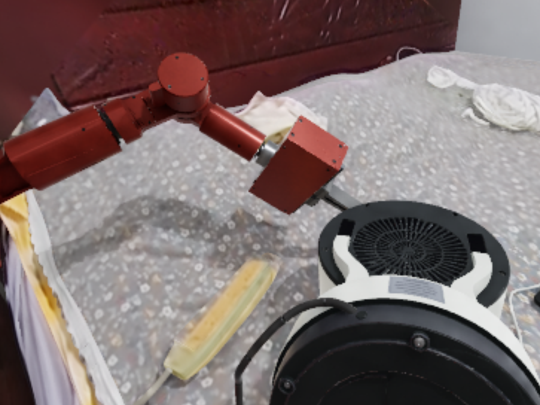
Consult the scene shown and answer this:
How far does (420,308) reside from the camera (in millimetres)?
235

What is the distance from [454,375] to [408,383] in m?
0.029

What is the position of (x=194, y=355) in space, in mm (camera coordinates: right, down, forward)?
(-78, 167, 439)

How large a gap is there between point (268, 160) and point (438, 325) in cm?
30.4

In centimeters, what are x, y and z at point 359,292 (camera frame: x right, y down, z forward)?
(6.7, 6.3, 26.0)

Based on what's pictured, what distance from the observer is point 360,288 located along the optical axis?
0.870 ft

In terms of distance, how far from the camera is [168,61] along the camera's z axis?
1.280 feet

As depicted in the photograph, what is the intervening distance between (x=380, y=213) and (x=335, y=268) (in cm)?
12.5

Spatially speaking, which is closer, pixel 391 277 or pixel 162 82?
pixel 391 277

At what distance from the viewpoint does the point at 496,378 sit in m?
0.210

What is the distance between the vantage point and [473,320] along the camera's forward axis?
0.741ft

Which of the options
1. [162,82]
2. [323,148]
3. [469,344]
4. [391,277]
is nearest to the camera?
[469,344]

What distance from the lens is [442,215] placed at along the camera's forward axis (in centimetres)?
43.4

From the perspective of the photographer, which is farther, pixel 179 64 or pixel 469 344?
pixel 179 64

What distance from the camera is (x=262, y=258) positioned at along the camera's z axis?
546 millimetres

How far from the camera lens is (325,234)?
0.423m

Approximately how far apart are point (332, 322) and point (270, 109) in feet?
1.633
